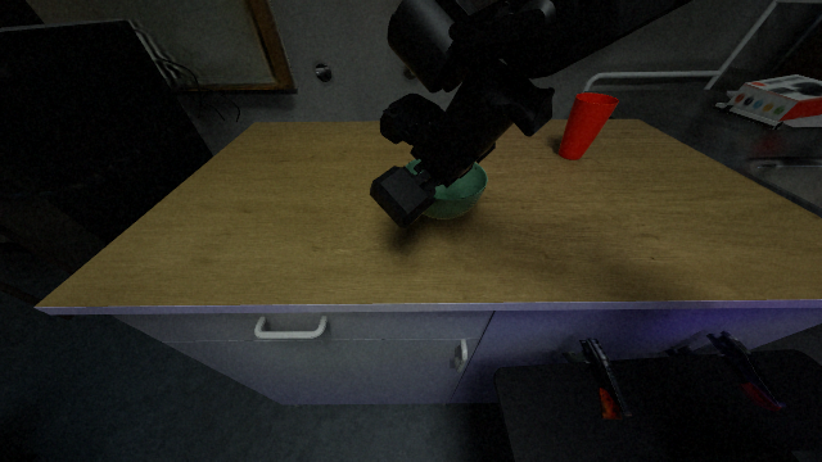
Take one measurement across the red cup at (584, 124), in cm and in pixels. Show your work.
Physical span ≈ 7.5 cm
Opposite edges: (569, 114), (598, 134)
Apparent span = √((598 − 569)² + (134 − 114)²) = 35 px
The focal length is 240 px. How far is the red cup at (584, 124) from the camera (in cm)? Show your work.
Distance = focal length × physical span / apparent span = 240 × 7.5 / 35 = 51.4 cm
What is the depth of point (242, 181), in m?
0.531
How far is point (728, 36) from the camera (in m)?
0.936
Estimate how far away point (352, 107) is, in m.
1.059
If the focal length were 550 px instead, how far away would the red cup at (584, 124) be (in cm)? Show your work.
Distance = focal length × physical span / apparent span = 550 × 7.5 / 35 = 117.9 cm
